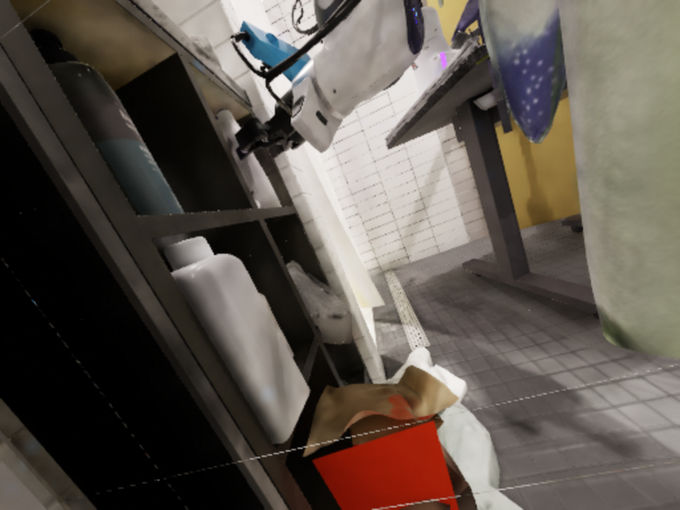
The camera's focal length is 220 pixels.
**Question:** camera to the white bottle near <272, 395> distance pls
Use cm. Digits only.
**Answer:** 20.8

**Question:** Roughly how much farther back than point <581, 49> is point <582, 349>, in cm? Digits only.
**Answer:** 42.8

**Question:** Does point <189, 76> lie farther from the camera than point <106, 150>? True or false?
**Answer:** true

